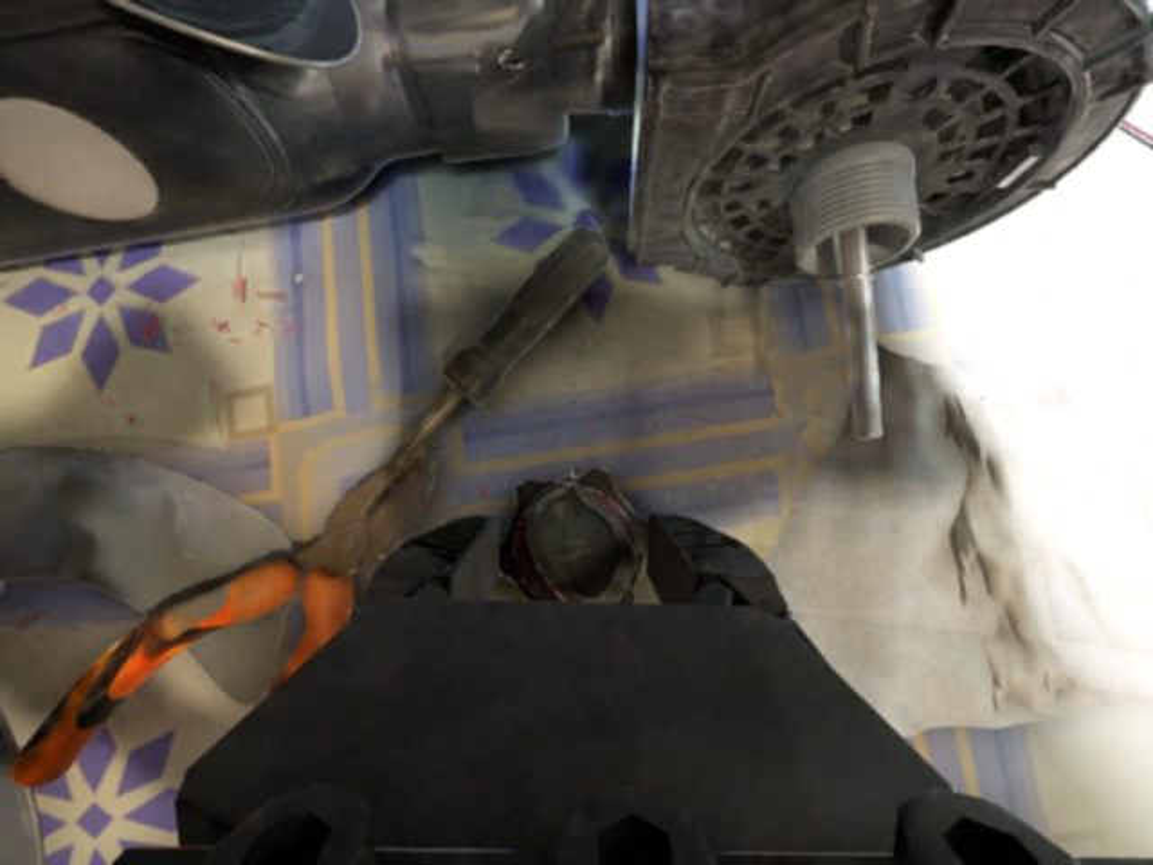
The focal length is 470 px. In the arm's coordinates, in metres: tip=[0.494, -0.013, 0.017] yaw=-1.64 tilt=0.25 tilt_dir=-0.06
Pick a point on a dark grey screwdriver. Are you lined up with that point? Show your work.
Dark grey screwdriver: at (570, 274)
Spot straight below the gripper: (573, 533)
Gap right in the image ≈ -0.001 m
Gap up in the image ≈ 0.112 m
Image right, in the arm's axes = (cos(yaw), sin(yaw)) = (cos(-1.64), sin(-1.64)) = (-0.069, -0.998)
Image up, in the arm's axes = (-sin(yaw), cos(yaw)) = (0.998, -0.069)
Move = gap right × image right + gap up × image up = -0.001 × (-0.069, -0.998) + 0.112 × (0.998, -0.069) = (0.112, -0.007) m
New position = tip + move = (0.494, -0.013) + (0.112, -0.007) = (0.606, -0.020) m
Distance to move = √(0.112² + (-0.007)²) = 0.112 m
Lined up (within 0.02 m)? 0.112 ≥ 0.02, so no
